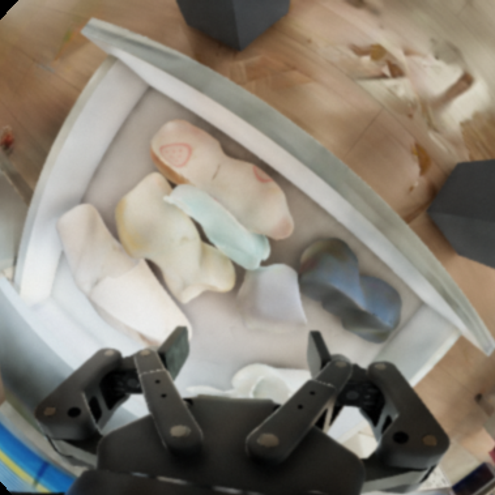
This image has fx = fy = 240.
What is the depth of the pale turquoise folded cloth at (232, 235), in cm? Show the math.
Real size ~ 9.2 cm
Endpoints: (172, 192), (265, 259)
Size in pixels = sqrt((265 - 172)**2 + (259 - 192)**2) = 115 px
Distance from the camera = focal length * real size / size in pixels = 240 * 9.2 / 115 = 19.2 cm
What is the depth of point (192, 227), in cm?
22.6
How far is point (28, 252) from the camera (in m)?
0.175
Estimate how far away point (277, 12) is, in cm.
27.4
